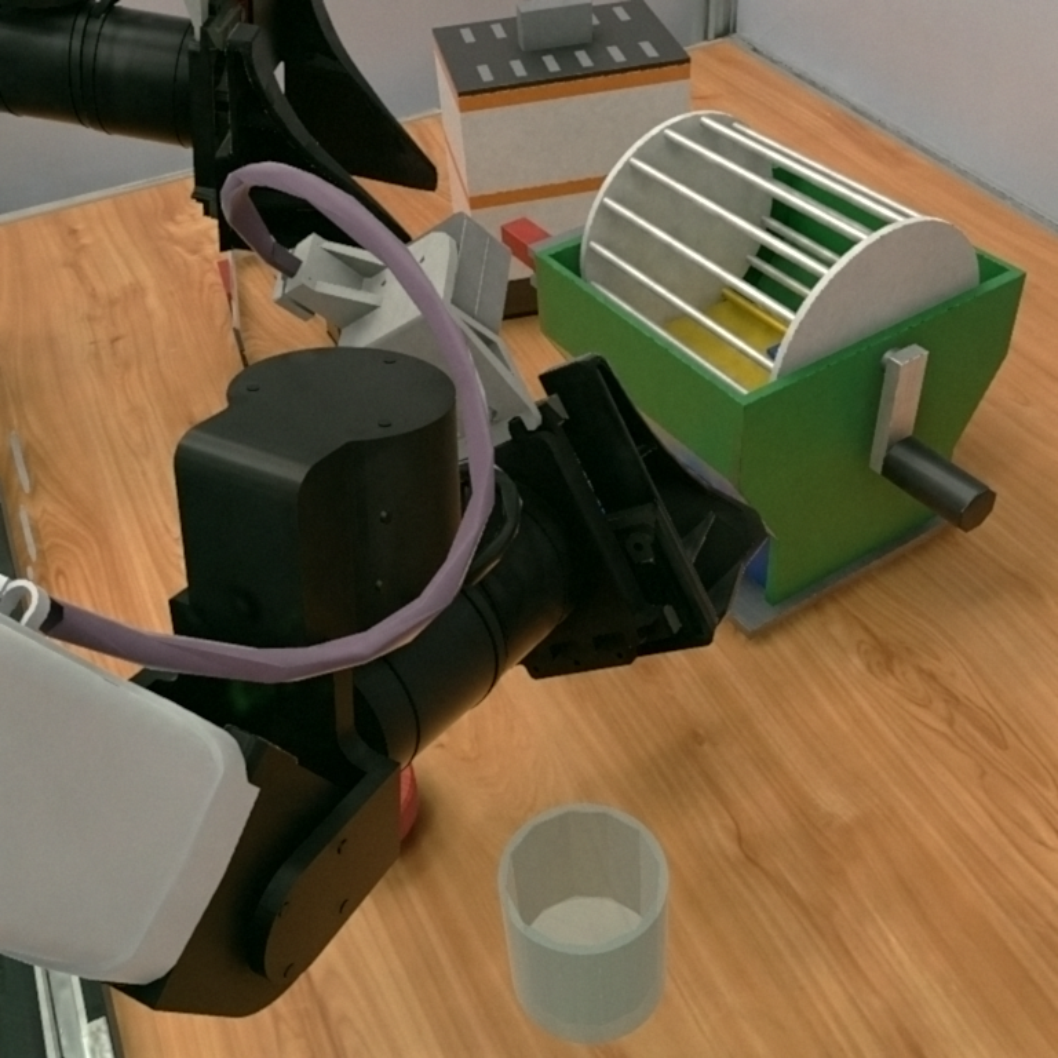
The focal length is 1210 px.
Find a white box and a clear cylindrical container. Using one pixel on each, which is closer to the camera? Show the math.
White box: at (537, 143), depth ≈ 72.8 cm
Clear cylindrical container: at (588, 963), depth ≈ 40.5 cm
Comparison: 40.5 < 72.8
Closer to the camera: clear cylindrical container
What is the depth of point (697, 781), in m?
0.528
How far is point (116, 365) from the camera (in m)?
0.803
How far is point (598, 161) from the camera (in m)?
0.743
